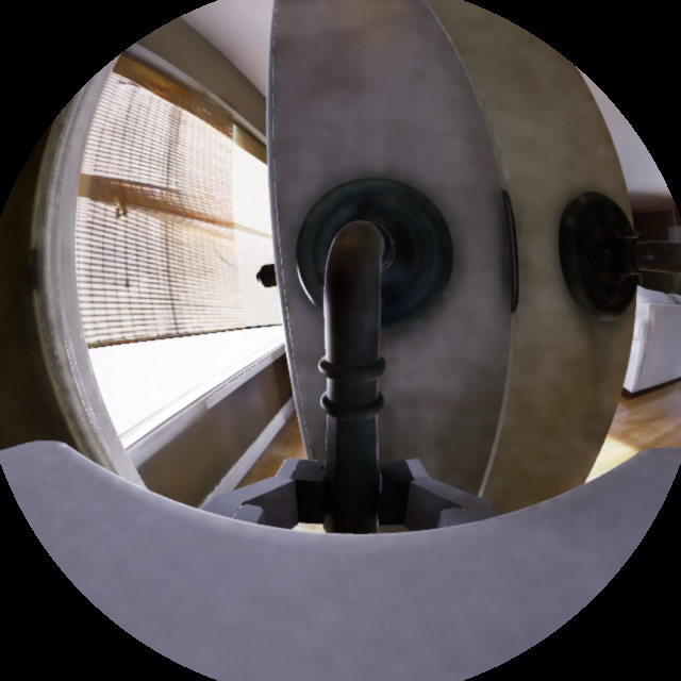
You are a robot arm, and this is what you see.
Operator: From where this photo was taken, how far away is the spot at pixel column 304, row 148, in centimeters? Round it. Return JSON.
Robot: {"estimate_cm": 10}
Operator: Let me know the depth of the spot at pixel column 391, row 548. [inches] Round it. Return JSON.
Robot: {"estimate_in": 1}
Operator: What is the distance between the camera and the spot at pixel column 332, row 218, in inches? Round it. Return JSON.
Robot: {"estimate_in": 4}
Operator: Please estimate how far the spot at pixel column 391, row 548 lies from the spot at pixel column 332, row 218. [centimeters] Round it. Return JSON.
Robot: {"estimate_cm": 11}
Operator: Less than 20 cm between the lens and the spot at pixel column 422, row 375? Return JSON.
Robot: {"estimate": true}
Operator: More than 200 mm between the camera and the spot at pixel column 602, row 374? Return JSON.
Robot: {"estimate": false}
